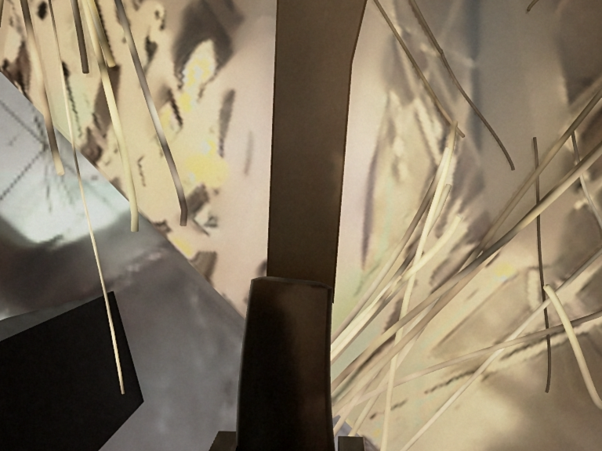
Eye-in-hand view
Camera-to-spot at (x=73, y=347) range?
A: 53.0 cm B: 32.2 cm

A: 53.0 cm

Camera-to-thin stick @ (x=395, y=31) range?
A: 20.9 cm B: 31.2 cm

A: 20.9 cm

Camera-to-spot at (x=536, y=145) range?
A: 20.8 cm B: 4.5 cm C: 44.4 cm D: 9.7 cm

A: 20.8 cm

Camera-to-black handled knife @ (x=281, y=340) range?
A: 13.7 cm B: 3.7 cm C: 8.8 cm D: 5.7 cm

A: 13.7 cm

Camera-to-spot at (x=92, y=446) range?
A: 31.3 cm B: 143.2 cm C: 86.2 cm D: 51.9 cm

D: 51.9 cm

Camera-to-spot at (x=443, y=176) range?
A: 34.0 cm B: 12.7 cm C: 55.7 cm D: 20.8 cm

D: 20.8 cm

